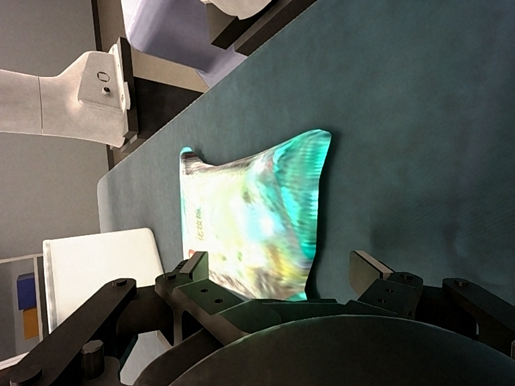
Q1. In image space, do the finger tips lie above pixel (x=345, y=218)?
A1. No.

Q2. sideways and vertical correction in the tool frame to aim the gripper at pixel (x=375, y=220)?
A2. To center pixel (x=375, y=220) on the tool axis, the gripper moves 0.066 metres to the right and 0.025 metres up.

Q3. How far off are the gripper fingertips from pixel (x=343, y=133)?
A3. It measures 0.104 metres.

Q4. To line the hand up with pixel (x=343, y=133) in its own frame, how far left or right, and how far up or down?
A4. The gripper should go 0.050 metres to the right and 0.086 metres up.

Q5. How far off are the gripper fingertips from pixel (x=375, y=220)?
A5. It measures 0.072 metres.

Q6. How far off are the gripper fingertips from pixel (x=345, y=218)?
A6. It measures 0.064 metres.

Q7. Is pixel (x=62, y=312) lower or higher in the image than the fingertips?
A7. In the image, pixel (x=62, y=312) appears lower than the fingertips.

